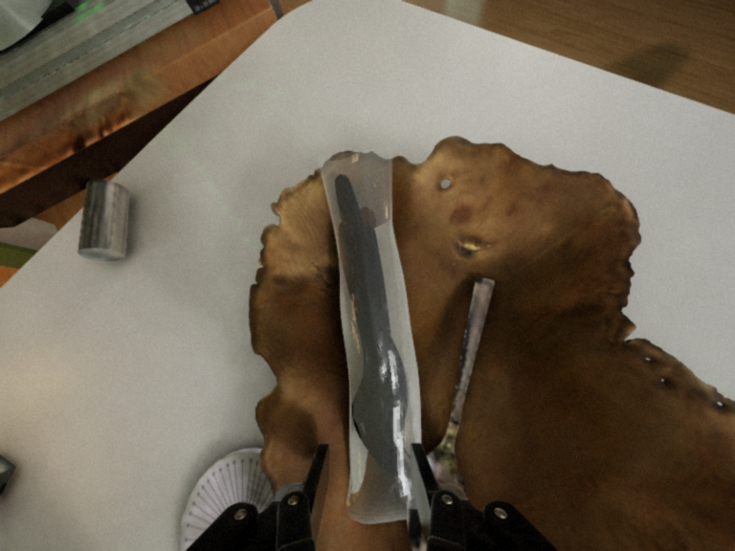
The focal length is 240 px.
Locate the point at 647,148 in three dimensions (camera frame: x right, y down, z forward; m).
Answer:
(0.218, -0.099, 0.185)

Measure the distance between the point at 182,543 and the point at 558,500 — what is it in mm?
245

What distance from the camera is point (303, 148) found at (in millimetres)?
249

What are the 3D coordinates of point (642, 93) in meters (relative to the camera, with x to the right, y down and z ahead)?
(0.228, -0.151, 0.197)

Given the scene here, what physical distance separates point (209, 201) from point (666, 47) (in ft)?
5.909

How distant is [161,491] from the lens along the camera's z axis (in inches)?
7.41

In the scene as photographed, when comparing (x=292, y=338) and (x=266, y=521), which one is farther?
(x=292, y=338)

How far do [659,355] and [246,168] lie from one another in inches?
13.34

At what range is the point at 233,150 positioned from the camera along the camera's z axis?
0.875 ft

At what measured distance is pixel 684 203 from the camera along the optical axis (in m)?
0.171

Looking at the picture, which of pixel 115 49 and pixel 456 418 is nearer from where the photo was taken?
pixel 456 418

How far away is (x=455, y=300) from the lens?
0.570ft

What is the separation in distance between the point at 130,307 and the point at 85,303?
0.061 meters

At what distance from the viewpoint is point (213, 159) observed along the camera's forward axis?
0.883 feet

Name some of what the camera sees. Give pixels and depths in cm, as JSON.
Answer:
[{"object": "plastic packaging", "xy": [372, 294], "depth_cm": 13.5}, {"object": "silver spoon", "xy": [480, 295], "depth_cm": 16.2}, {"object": "metal cylinder", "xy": [100, 193], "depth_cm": 24.6}]

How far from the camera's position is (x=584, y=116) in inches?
7.92

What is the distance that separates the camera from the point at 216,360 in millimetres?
207

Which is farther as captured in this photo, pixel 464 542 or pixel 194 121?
pixel 194 121
